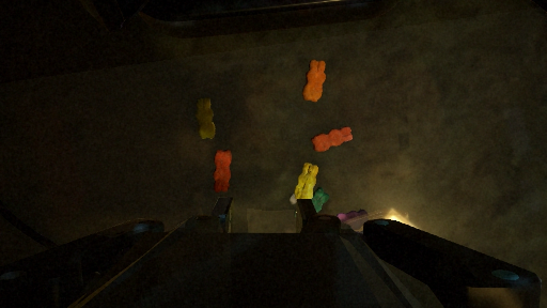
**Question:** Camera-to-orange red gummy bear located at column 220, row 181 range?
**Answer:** I'd estimate 30.6cm.

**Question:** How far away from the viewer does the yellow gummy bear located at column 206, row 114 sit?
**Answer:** About 30.1cm from the camera.

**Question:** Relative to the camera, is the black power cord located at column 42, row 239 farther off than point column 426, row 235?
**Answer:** Yes

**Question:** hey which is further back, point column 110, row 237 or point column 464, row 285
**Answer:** Farther: point column 110, row 237

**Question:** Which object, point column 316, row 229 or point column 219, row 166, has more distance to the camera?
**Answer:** Point column 219, row 166, I'd say.

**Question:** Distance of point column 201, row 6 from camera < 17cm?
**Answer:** No

